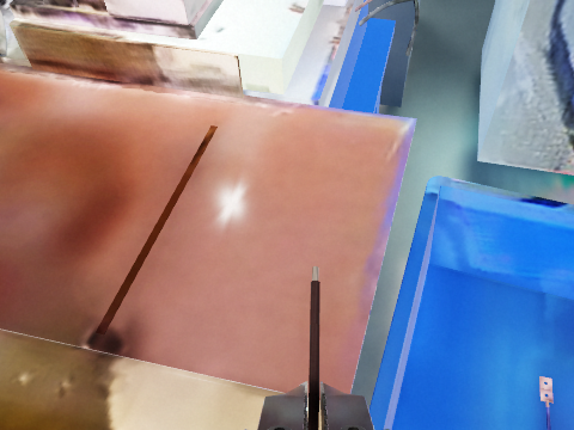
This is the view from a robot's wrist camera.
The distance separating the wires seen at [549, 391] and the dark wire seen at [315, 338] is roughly 20.7 inches.
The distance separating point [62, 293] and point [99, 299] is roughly 0.8 inches.
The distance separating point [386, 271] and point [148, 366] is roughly 38.4 inches.
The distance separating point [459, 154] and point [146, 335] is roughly 50.6 inches.
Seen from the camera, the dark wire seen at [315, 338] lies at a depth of 7.3 inches.
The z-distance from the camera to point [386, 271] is 46.0 inches.
